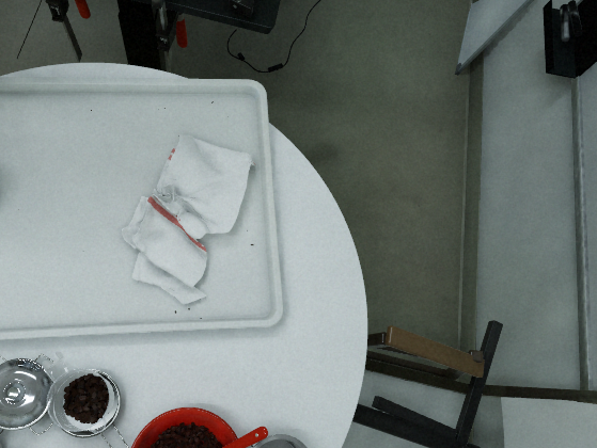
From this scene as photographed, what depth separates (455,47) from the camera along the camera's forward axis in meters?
2.00

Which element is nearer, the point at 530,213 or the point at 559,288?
the point at 559,288

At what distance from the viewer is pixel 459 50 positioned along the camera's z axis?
6.557 ft

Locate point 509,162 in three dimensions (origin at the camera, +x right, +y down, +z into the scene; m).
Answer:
(0.635, -0.182, 1.553)

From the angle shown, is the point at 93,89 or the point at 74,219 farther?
the point at 93,89

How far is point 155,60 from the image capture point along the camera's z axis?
1.15 m

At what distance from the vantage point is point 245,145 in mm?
896

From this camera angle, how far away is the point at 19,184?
31.37 inches

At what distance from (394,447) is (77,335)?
0.78 meters

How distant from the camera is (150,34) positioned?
3.525ft

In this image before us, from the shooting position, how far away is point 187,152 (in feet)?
2.70

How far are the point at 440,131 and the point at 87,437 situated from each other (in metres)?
1.57

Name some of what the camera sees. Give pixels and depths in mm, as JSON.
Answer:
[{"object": "white towel", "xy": [202, 207], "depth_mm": 804}]

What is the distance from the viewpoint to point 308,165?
2.992 feet

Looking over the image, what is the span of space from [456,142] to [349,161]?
0.42 metres

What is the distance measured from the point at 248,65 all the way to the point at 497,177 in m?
0.93

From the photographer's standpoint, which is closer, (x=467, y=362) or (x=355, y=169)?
(x=467, y=362)

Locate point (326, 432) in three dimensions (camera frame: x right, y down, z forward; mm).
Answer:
(44, 330, 765)
